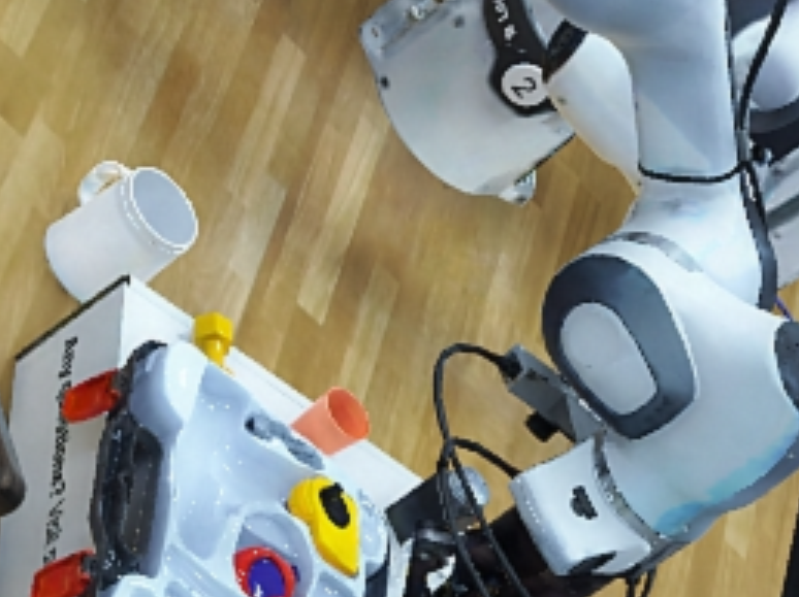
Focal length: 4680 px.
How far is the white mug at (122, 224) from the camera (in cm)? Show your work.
Actual size ≈ 10.5 cm
Opposite edges: (63, 284), (170, 178)
Size in pixels = √((170 − 63)² + (284 − 178)²) = 151 px
Distance = focal length × actual size / size in pixels = 4680 × 10.5 / 151 = 325.4 cm
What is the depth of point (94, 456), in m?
2.985
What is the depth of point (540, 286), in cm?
369.9
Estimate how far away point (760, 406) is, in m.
2.714
